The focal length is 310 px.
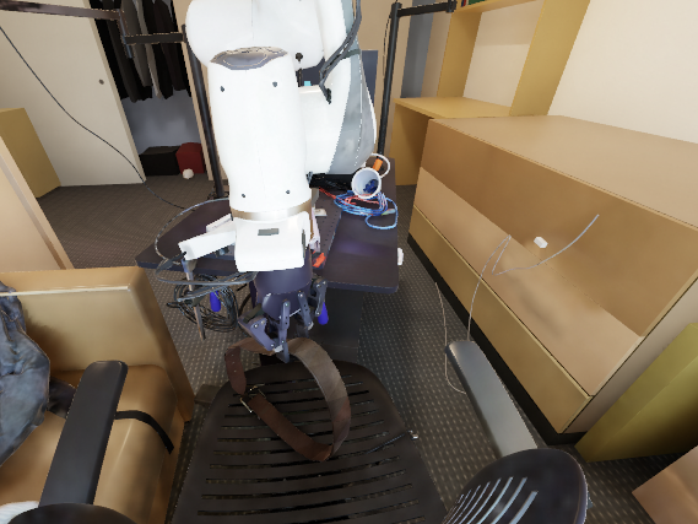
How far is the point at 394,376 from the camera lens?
1267 millimetres

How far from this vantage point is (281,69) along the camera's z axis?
27.1 centimetres

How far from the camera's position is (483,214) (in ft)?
4.59

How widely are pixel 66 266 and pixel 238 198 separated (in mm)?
1608

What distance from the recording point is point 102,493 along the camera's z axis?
503 millimetres

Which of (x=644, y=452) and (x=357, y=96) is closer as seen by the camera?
(x=357, y=96)

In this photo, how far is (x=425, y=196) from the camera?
6.430 feet

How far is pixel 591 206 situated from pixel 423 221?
3.526 ft

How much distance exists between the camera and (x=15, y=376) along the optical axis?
0.52 metres

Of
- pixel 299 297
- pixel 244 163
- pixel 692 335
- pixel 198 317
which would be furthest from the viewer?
pixel 692 335

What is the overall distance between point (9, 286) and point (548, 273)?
1.45 meters

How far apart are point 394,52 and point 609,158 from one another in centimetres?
79.7

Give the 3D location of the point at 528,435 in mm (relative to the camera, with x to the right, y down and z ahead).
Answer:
(219, 222, 408)

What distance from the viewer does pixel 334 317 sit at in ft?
4.21

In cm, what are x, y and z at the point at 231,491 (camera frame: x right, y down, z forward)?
(-22.7, 43.2, 52.5)

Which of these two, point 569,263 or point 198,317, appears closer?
point 198,317

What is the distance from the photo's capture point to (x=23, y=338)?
1.841 feet
